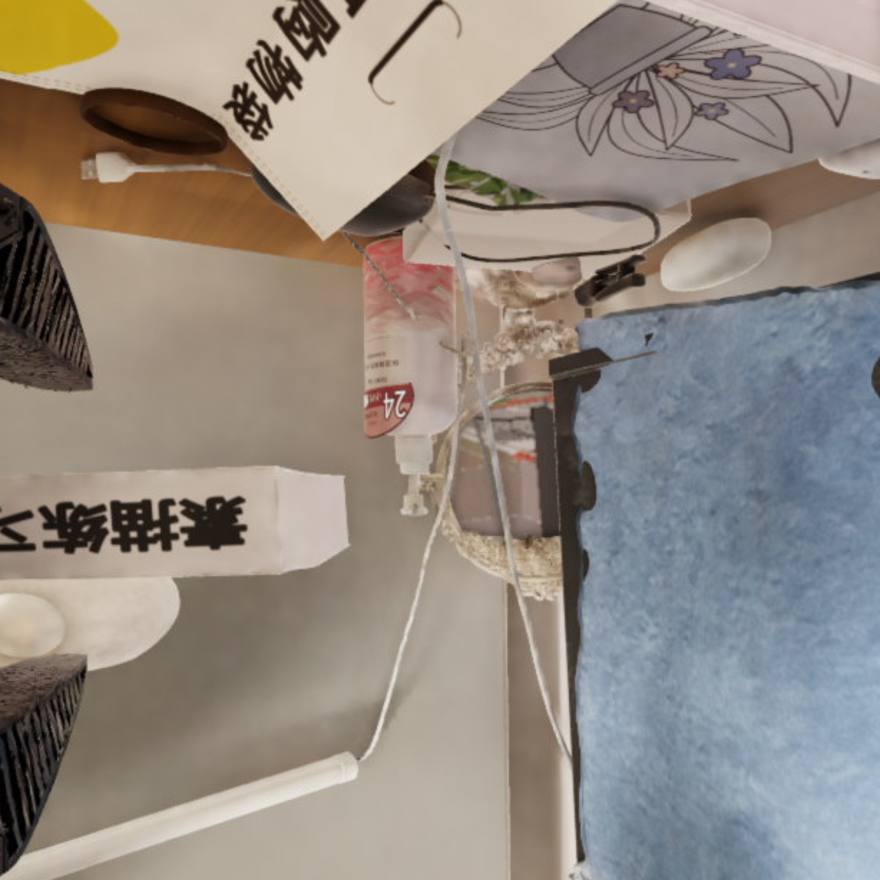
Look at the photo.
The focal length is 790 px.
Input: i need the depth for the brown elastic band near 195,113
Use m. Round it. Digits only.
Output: 0.35
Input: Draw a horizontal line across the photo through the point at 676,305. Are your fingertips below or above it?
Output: below
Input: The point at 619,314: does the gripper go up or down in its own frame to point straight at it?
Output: up
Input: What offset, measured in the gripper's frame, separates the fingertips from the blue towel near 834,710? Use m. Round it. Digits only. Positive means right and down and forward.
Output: (+0.25, +0.08, +0.16)
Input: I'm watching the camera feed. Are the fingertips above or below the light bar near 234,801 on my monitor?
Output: above
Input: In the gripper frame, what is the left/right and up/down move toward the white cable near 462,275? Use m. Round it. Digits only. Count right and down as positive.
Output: (+0.10, -0.14)
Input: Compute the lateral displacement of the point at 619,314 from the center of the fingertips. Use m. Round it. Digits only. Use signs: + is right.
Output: +0.19
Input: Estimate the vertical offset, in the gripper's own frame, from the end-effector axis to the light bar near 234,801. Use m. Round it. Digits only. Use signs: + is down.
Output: +0.19
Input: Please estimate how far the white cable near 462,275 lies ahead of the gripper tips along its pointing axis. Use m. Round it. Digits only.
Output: 0.27
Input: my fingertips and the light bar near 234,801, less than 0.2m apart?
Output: no
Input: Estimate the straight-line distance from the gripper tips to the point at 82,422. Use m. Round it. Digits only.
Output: 0.35
